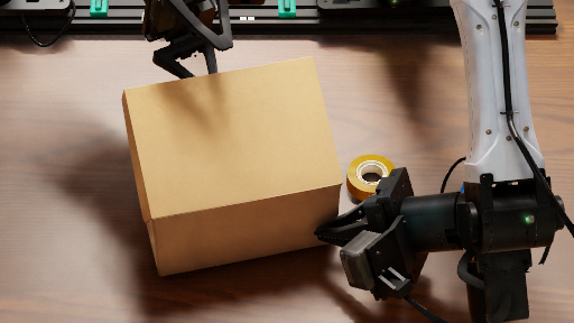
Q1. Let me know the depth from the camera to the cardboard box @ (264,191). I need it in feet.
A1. ~3.9 feet

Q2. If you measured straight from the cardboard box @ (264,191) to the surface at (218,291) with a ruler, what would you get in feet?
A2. ~0.4 feet

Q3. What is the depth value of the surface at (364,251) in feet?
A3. ~3.7 feet

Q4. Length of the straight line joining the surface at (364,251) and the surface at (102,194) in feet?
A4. ~1.1 feet

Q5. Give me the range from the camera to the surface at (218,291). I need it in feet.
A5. ~4.0 feet

